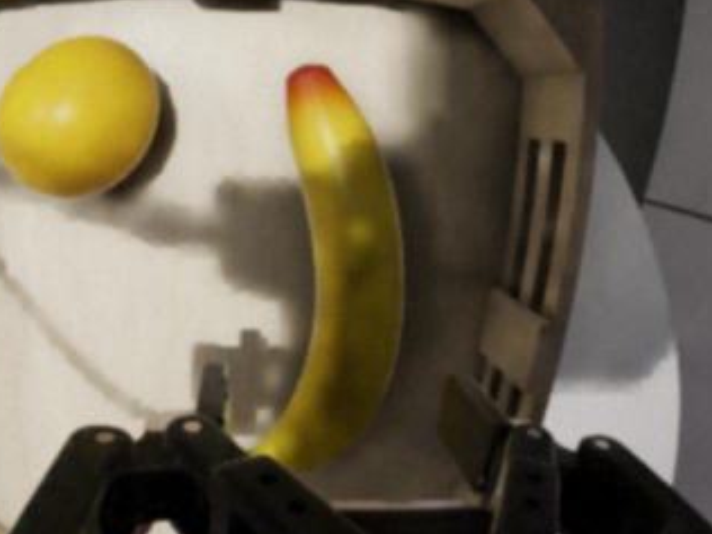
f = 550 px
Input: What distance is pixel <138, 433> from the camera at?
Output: Around 236 mm.
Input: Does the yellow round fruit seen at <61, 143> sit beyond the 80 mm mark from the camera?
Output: yes
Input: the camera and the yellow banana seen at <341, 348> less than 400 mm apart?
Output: yes
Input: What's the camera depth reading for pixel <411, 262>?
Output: 245 mm, roughly.
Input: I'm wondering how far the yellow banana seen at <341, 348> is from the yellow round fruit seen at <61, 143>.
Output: Somewhere around 124 mm.
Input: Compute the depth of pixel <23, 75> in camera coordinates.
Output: Maybe 153 mm.
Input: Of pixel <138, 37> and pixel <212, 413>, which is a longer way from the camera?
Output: Pixel <138, 37> is further away.
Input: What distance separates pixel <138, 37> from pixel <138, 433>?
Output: Close to 179 mm.
